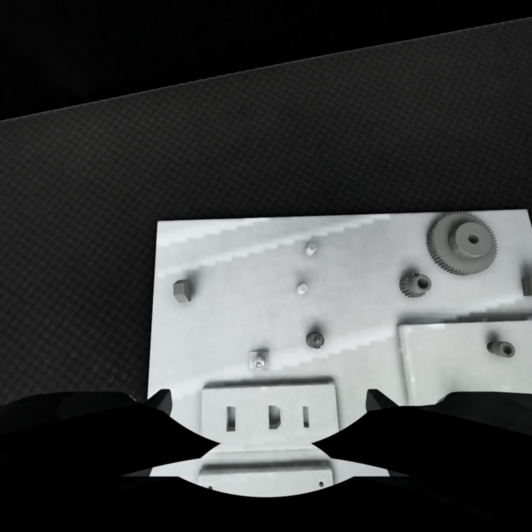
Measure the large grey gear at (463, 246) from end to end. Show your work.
Real size ≈ 6.2 cm
Edges: (445, 216), (479, 272)
Apparent size = √((479 - 445)² + (272 - 216)²) = 66 px
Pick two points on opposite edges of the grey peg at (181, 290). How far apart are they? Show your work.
Real size ≈ 2.0 cm
Edges: (181, 280), (182, 302)
Apparent size = √((182 - 181)² + (302 - 280)²) = 22 px
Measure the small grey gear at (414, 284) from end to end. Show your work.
Real size ≈ 2.3 cm
Edges: (412, 273), (418, 297)
Apparent size = √((418 - 412)² + (297 - 273)²) = 25 px
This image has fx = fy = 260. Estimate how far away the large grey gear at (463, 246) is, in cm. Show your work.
Distance = focal length · real size / apparent size = 260 · 6.2 / 66 = 24.4 cm
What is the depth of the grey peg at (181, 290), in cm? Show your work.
Distance = focal length · real size / apparent size = 260 · 2.0 / 22 = 23.6 cm
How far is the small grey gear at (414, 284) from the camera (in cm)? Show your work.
Distance = focal length · real size / apparent size = 260 · 2.3 / 25 = 23.9 cm
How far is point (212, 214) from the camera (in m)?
0.28
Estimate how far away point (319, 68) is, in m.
0.32
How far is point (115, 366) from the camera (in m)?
0.25
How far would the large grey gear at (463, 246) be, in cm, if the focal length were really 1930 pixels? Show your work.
Distance = focal length · real size / apparent size = 1930 · 6.2 / 66 = 181.3 cm
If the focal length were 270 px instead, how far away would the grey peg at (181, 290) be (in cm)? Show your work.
Distance = focal length · real size / apparent size = 270 · 2.0 / 22 = 24.5 cm
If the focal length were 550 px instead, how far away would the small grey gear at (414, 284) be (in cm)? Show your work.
Distance = focal length · real size / apparent size = 550 · 2.3 / 25 = 50.6 cm
